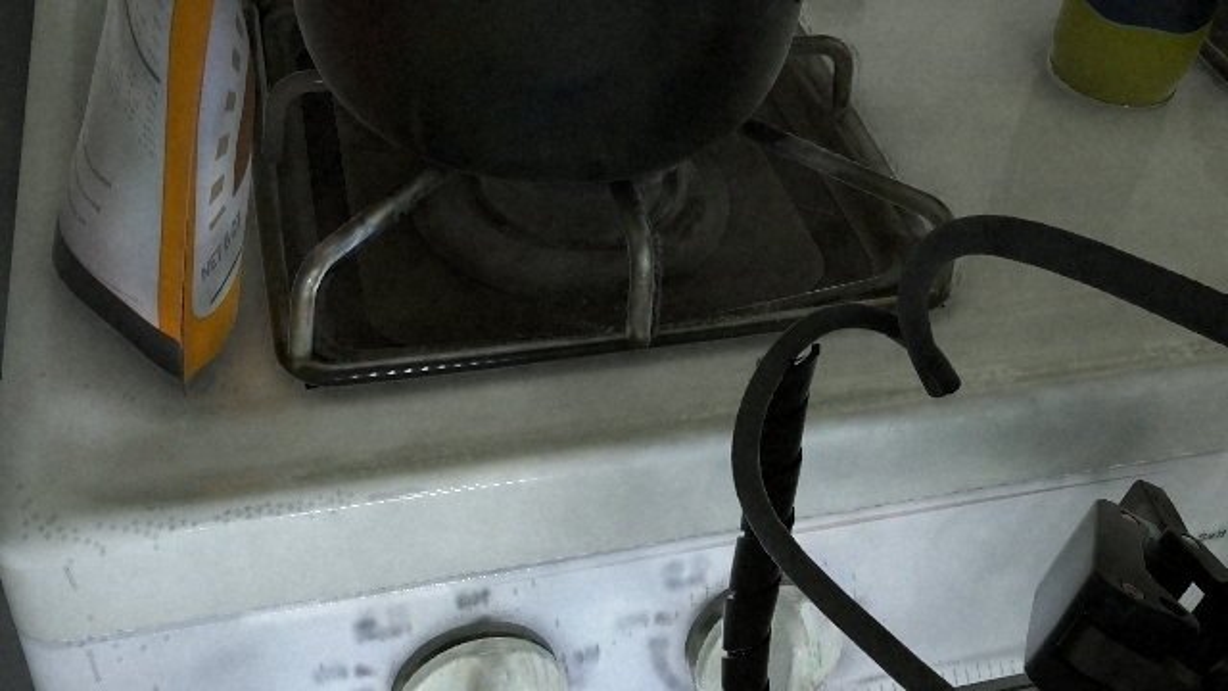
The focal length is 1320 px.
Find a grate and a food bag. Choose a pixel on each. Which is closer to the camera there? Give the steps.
Grate: pixel (267, 133), depth ≈ 44.2 cm
Food bag: pixel (183, 183), depth ≈ 32.2 cm
Compare the depths: 32.2 < 44.2
Closer: food bag
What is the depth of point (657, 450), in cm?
36.3
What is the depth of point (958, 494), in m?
0.406
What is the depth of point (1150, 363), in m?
0.404
